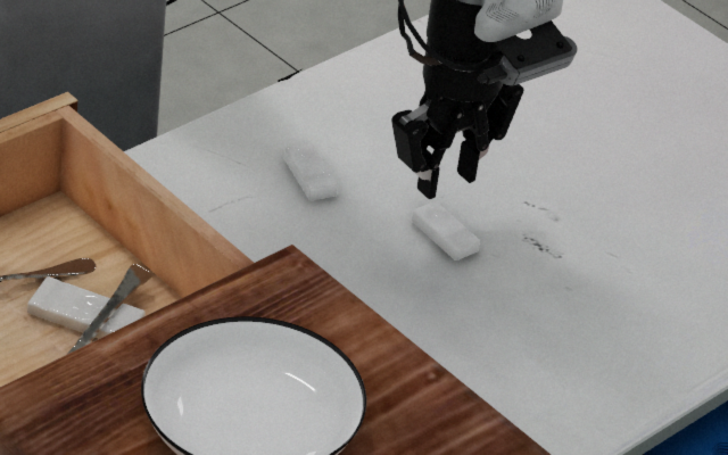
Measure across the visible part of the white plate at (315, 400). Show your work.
True size ≈ 17.7 cm
Opposite edges: (141, 385), (363, 385)
Size in the image = 363 - 141 = 222 px
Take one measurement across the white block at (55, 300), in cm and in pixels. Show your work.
True size ≈ 6.0 cm
Opposite edges: (34, 293), (96, 315)
Size in the image = √((96 - 34)² + (315 - 293)²) = 66 px
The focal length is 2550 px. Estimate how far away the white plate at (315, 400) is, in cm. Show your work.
Depth = focal length · true size / size in the image = 2550 · 17.7 / 222 = 203.3 cm
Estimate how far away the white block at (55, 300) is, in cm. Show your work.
Depth = focal length · true size / size in the image = 2550 · 6.0 / 66 = 231.8 cm
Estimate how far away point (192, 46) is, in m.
3.534
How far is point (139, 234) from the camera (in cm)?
230.6
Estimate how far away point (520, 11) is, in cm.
223.5
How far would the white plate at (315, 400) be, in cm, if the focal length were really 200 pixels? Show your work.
Depth = focal length · true size / size in the image = 200 · 17.7 / 222 = 15.9 cm
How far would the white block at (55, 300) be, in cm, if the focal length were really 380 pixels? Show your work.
Depth = focal length · true size / size in the image = 380 · 6.0 / 66 = 34.5 cm
